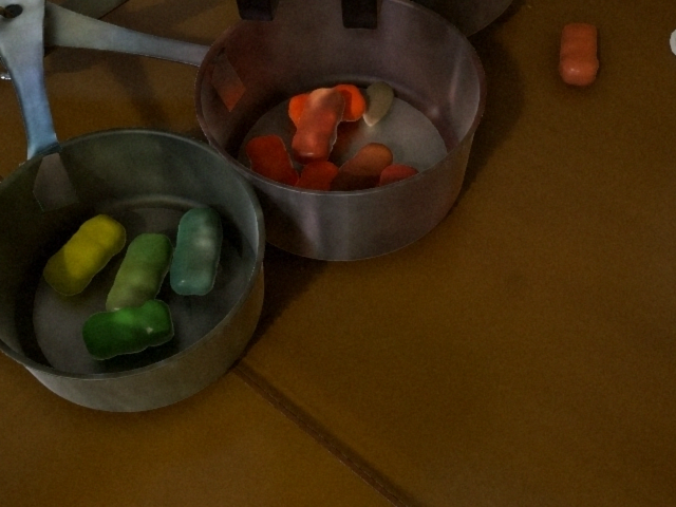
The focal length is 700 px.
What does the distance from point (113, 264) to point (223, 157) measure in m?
0.042

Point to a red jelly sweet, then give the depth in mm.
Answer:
[320,128], 191 mm

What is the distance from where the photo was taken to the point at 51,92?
0.725 ft

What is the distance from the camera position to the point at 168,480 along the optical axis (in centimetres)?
15.3

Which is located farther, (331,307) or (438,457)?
(331,307)

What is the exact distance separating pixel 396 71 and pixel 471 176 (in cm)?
4.1

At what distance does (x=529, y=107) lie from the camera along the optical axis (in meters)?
0.211

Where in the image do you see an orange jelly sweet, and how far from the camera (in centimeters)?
[584, 58], 21.1 centimeters

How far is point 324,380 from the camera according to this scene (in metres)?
0.165

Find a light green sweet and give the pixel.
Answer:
[151,256]

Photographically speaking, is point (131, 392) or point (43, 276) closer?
point (131, 392)

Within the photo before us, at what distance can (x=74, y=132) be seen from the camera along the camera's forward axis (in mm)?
211

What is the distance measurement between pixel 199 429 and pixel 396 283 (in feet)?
0.197

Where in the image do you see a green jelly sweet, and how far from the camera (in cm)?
(109,334), 16.2 cm

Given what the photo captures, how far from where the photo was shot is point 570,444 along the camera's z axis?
6.11 inches

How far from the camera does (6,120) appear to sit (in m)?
0.215

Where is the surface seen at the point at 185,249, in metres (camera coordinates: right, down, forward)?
(-0.037, -0.001, 0.171)

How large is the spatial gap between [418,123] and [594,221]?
57mm

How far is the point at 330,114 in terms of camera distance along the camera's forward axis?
0.630ft

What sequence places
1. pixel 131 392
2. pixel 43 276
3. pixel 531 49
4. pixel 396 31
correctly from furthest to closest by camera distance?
1. pixel 531 49
2. pixel 396 31
3. pixel 43 276
4. pixel 131 392

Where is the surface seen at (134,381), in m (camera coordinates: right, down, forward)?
(-0.041, 0.026, 0.143)
